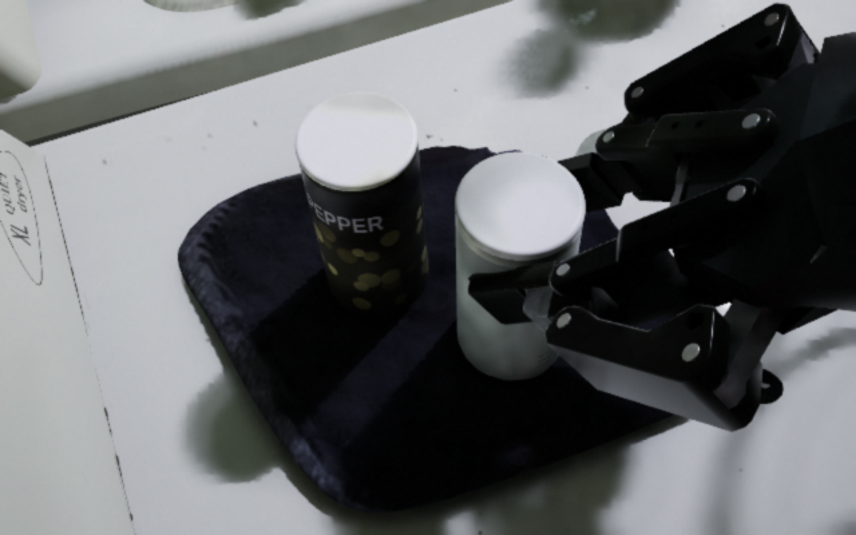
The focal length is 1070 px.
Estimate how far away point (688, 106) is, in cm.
35.6
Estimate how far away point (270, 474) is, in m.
0.402
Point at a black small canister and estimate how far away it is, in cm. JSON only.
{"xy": [376, 201], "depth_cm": 35.8}
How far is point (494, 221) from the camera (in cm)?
33.9
